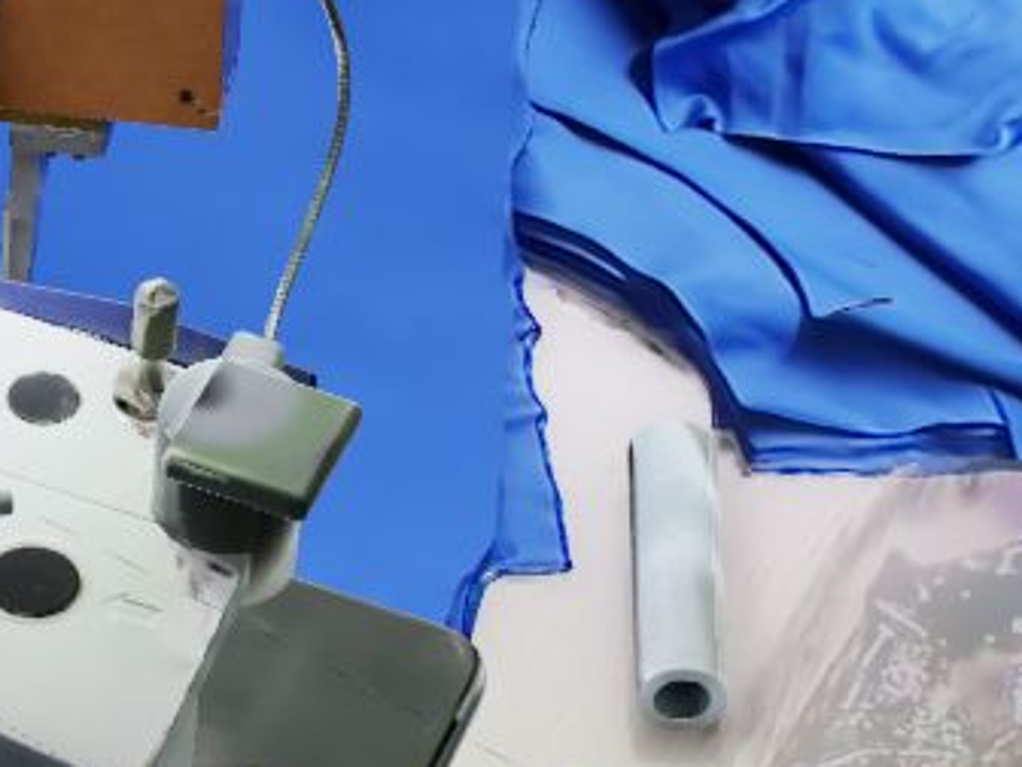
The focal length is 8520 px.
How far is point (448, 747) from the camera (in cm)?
233.2
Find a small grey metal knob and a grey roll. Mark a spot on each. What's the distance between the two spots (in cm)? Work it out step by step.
Small grey metal knob: at (147, 388), depth ≈ 220.7 cm
Grey roll: at (664, 698), depth ≈ 248.7 cm
Gap across the image ≈ 17.2 cm
Depth gap = 248.7 - 220.7 = 28.0 cm
Straight-line distance = sqrt(gap across the image^2 + depth gap^2) = sqrt(17.2^2 + 28.0^2) = 32.9 cm
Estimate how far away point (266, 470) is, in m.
2.148
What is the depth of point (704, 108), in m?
2.654
